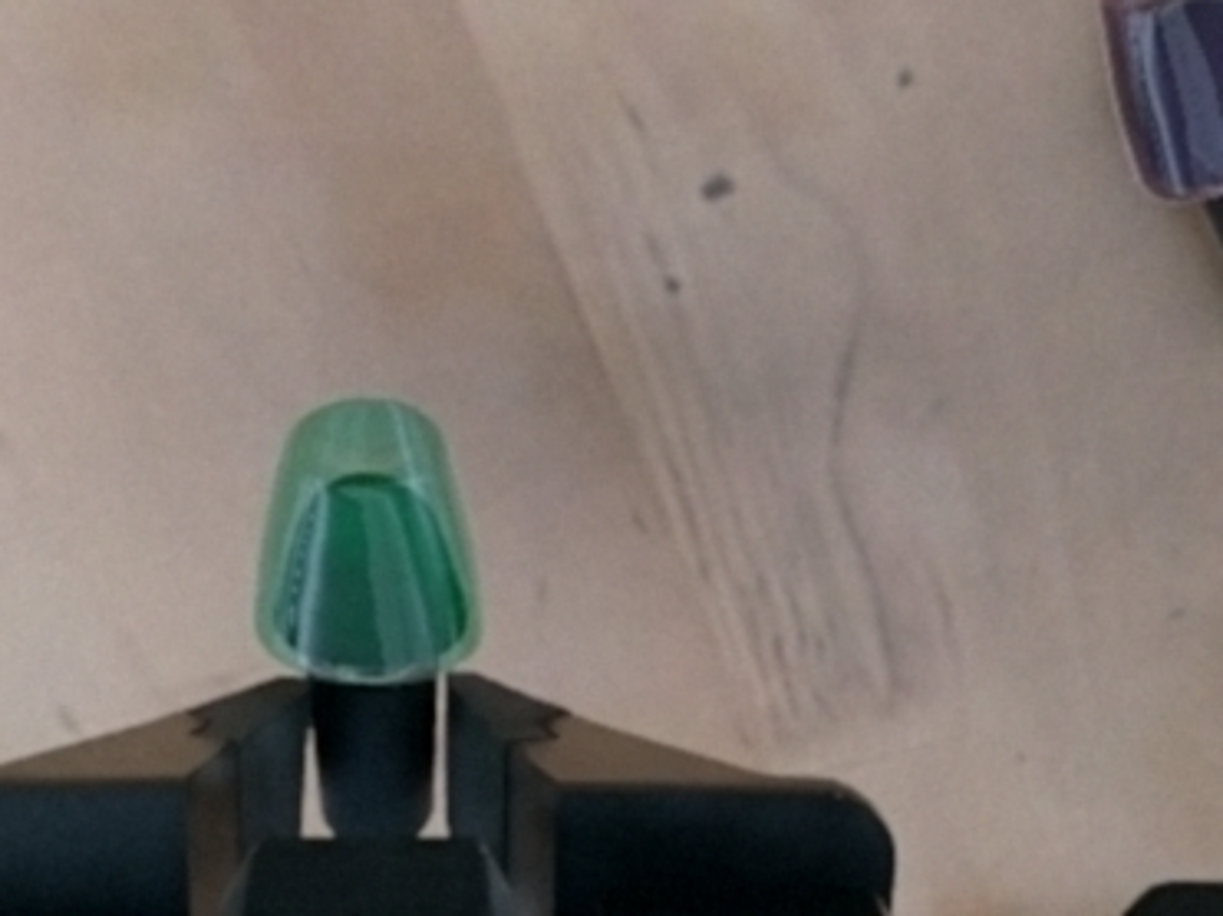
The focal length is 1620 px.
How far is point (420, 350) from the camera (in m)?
0.250
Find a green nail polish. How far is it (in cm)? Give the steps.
Pixel: (400, 584)
Edge pixels: (370, 395), (370, 682)
Span in the image = 682 - 395 = 287 px
Real span ≈ 3.3 cm
Depth = focal length · real span / span in the image = 1620 · 3.3 / 287 = 18.6 cm
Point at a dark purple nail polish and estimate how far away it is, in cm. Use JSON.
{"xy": [1204, 4], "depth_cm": 19.9}
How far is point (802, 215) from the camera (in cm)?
23.5
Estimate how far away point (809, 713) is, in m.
0.284
